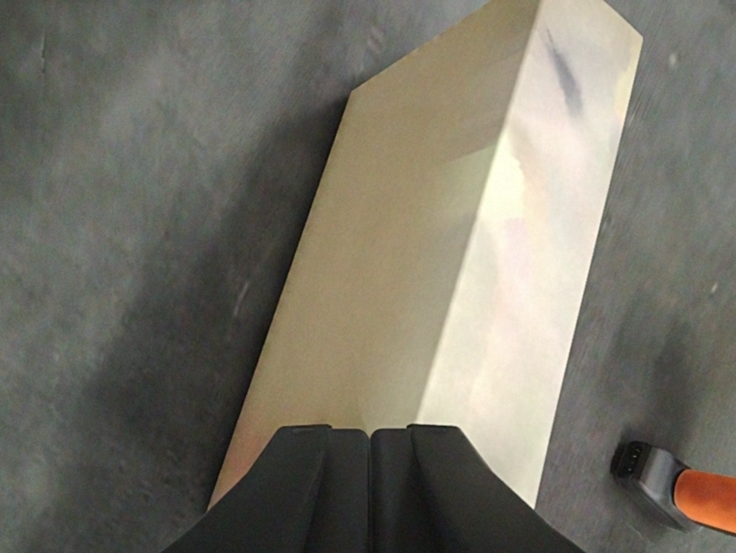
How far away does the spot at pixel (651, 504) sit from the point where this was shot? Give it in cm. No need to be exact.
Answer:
44
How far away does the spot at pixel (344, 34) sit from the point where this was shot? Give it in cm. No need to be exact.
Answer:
37
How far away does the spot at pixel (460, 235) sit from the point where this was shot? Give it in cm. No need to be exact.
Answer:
21
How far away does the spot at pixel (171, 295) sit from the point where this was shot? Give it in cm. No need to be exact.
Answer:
31
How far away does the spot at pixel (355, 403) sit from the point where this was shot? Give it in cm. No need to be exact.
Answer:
23
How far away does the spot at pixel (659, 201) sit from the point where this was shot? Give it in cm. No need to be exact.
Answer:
50
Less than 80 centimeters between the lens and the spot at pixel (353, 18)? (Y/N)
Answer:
Y
